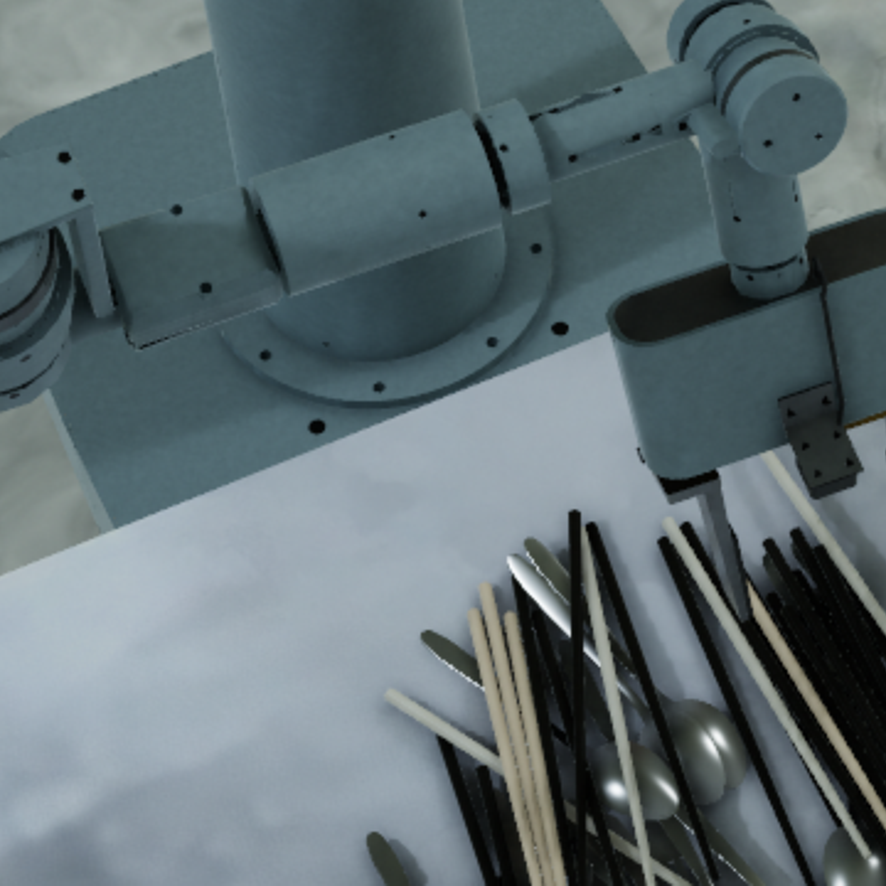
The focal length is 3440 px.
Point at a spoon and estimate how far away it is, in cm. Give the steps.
Position in the image: (700, 776)
Opposite edges: (683, 711), (715, 801)
Size in pixels = √((715 − 683)² + (801 − 711)²) = 96 px
Actual size ≈ 5.2 cm
Distance from the camera = focal length × actual size / size in pixels = 3440 × 5.2 / 96 = 186.3 cm
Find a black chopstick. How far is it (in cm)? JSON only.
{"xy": [582, 668], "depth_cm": 182.2}
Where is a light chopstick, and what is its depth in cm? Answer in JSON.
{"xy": [486, 759], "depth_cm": 180.2}
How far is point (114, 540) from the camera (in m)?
1.90
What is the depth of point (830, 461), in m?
1.62
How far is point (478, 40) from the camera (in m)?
2.61
